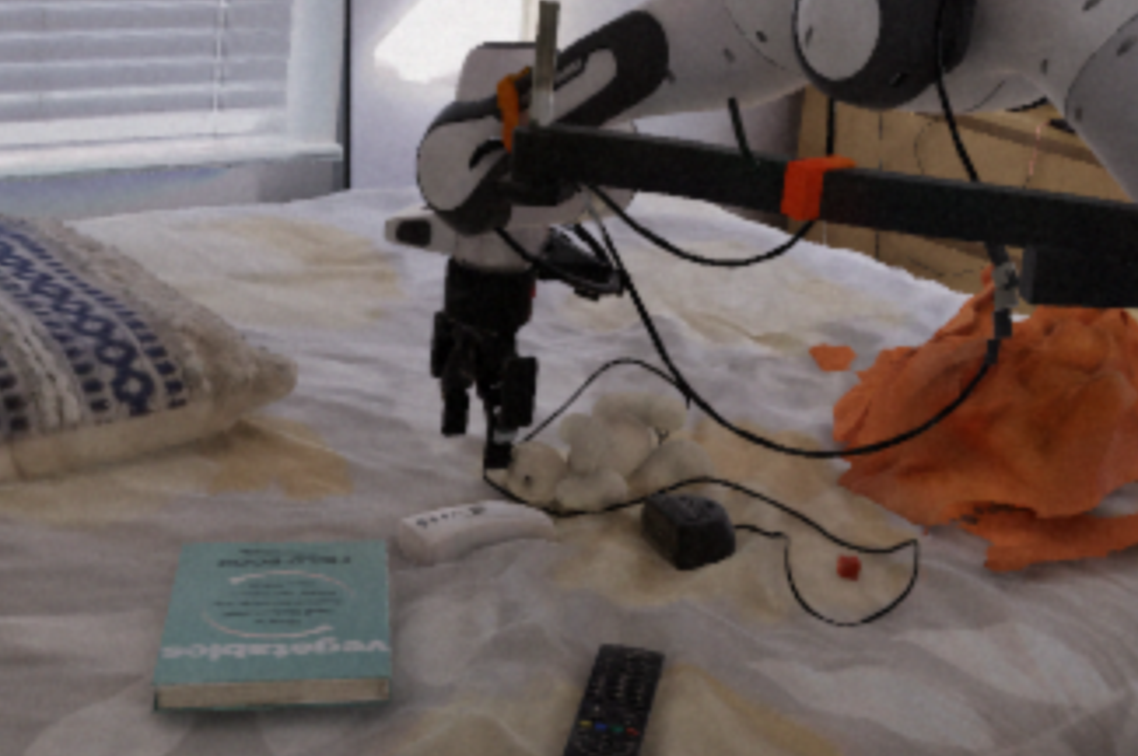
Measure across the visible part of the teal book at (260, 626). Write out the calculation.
True size ≈ 15.9 cm
Edges: (164, 628), (387, 624)
Size in the image = √((387 − 164)² + (628 − 624)²) = 223 px
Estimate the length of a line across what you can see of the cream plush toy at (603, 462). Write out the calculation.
True size ≈ 8.1 cm
Edges: (591, 416), (615, 503)
Size in the image = √((615 − 591)² + (503 − 416)²) = 90 px
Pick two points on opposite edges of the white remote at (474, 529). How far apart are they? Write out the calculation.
True size ≈ 13.1 cm
Edges: (399, 545), (546, 514)
Size in the image = √((546 − 399)² + (545 − 514)²) = 150 px
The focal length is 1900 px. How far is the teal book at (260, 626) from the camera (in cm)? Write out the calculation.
Distance = focal length × true size ÷ size in the image = 1900 × 15.9 ÷ 223 = 135.5 cm
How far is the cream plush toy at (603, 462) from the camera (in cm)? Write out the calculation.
Distance = focal length × true size ÷ size in the image = 1900 × 8.1 ÷ 90 = 171.0 cm
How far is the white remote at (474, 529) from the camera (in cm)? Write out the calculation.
Distance = focal length × true size ÷ size in the image = 1900 × 13.1 ÷ 150 = 165.9 cm
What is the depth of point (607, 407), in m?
1.78
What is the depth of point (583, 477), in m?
1.70
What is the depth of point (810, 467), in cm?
186.5
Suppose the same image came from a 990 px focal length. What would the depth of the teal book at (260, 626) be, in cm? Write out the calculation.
Distance = focal length × true size ÷ size in the image = 990 × 15.9 ÷ 223 = 70.6 cm
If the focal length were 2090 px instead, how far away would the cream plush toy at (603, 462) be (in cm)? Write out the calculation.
Distance = focal length × true size ÷ size in the image = 2090 × 8.1 ÷ 90 = 188.1 cm
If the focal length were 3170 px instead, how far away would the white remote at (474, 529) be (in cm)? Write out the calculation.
Distance = focal length × true size ÷ size in the image = 3170 × 13.1 ÷ 150 = 276.8 cm
